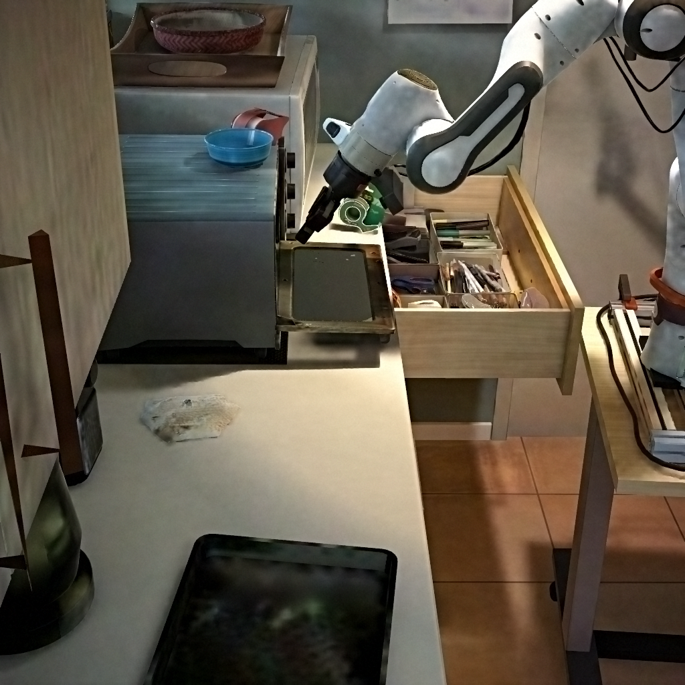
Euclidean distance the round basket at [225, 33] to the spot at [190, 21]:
24 cm
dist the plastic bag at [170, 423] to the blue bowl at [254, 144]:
56 cm
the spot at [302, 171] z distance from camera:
200 cm
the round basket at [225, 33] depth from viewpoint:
211 cm
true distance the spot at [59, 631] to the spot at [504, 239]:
177 cm
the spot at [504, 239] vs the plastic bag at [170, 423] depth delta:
114 cm
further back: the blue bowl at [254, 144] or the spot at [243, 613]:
The blue bowl at [254, 144]
